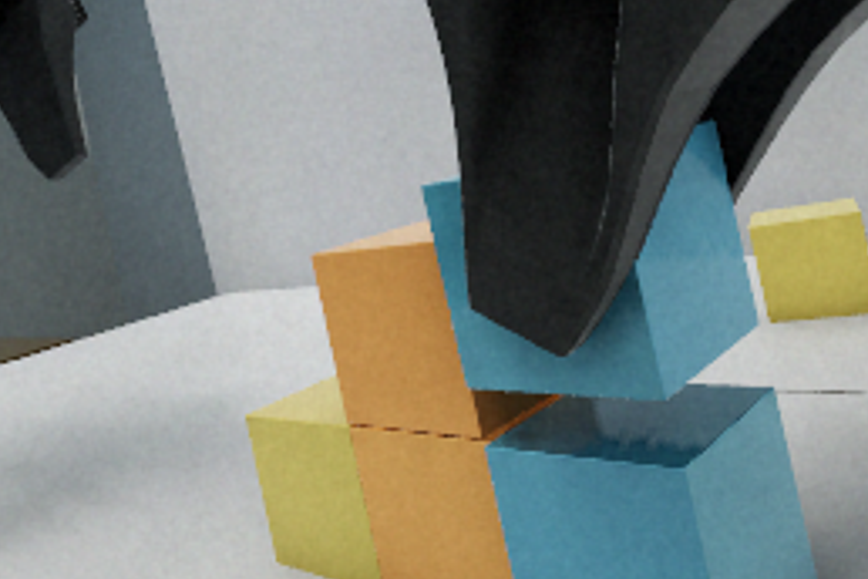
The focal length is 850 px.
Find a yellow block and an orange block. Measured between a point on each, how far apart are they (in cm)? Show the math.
Yellow block: at (314, 415), depth ≈ 21.0 cm
Orange block: at (422, 472), depth ≈ 18.1 cm
Difference across the image ≈ 2.4 cm
Depth difference = 21.0 - 18.1 = 2.9 cm
Total distance = sqrt(difference across the image^2 + depth difference^2) = sqrt(2.4^2 + 2.9^2) = 3.8 cm
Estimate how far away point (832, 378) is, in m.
0.27
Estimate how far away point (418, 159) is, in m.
0.65
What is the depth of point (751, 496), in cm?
14.9
